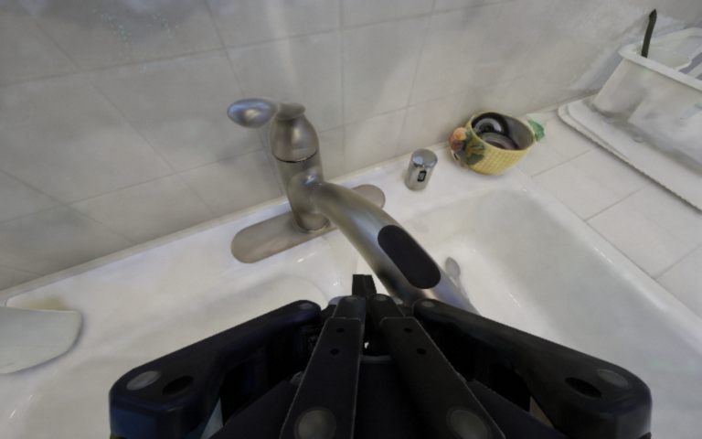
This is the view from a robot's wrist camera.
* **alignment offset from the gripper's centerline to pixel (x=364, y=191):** Right by 17 millimetres, up by 76 millimetres
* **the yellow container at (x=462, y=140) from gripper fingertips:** 381 millimetres
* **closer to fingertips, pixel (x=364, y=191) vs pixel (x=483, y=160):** Pixel (x=364, y=191)
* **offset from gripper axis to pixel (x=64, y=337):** Left by 348 millimetres, down by 104 millimetres
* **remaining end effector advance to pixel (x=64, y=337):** 115 millimetres
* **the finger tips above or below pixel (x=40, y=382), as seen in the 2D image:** Above
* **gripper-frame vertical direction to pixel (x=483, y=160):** Up
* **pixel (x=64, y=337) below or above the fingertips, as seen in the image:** Below
